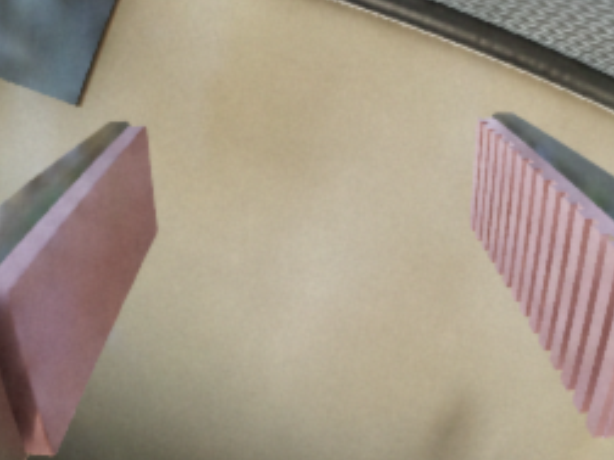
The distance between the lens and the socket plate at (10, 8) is 0.330 metres.
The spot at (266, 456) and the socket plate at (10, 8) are 0.303 metres apart.
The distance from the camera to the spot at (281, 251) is 0.340 metres.
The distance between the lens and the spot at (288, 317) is 0.342 metres.
